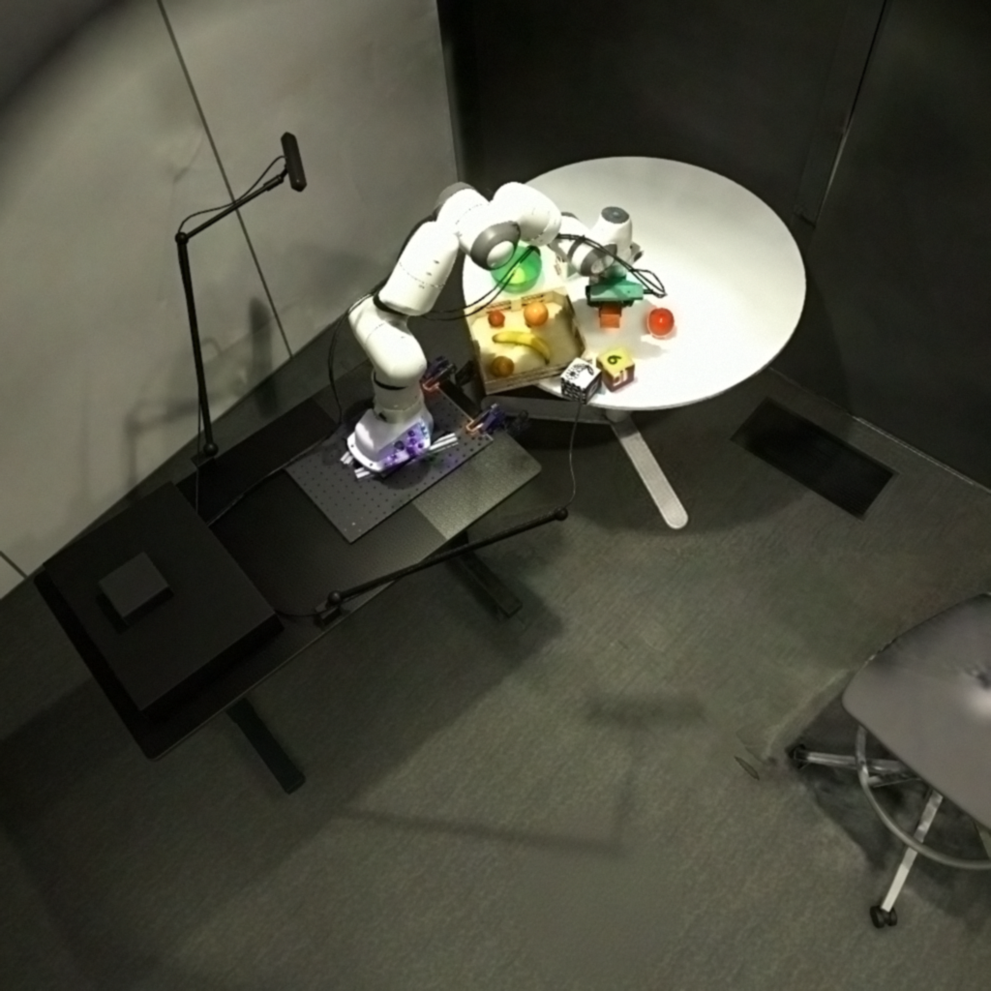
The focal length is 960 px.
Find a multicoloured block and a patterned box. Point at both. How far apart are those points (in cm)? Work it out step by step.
Multicoloured block: at (615, 364), depth ≈ 255.1 cm
Patterned box: at (583, 376), depth ≈ 253.7 cm
Difference across the image ≈ 9.3 cm
Depth difference = 255.1 - 253.7 = 1.4 cm
Total distance = √(difference across the image² + depth difference²) = √(9.3² + 1.4²) = 9.4 cm
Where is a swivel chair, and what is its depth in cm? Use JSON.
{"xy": [943, 735], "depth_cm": 221.2}
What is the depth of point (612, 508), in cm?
326.5
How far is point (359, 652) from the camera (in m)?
3.034
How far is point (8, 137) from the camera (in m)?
2.358
